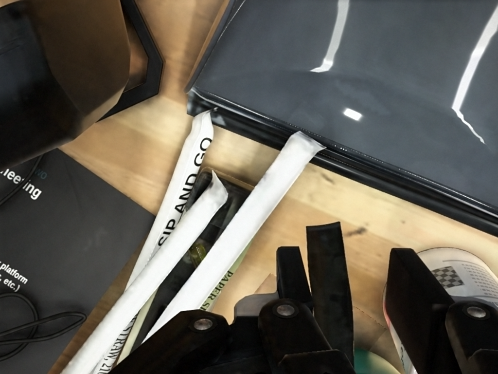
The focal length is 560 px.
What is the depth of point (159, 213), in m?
0.347
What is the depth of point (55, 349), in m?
0.349
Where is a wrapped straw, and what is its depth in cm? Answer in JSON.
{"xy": [213, 194], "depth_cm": 32.0}
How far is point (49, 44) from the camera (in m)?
0.176
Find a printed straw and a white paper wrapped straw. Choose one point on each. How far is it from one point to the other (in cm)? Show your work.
Printed straw: at (201, 131), depth ≈ 32.7 cm
White paper wrapped straw: at (216, 276), depth ≈ 33.9 cm
Offset in the image plane ≈ 8.7 cm
Depth offset = 33.9 − 32.7 = 1.2 cm
Straight-line distance = √(offset in the image plane² + depth offset²) = √(8.7² + 1.2²) = 8.8 cm
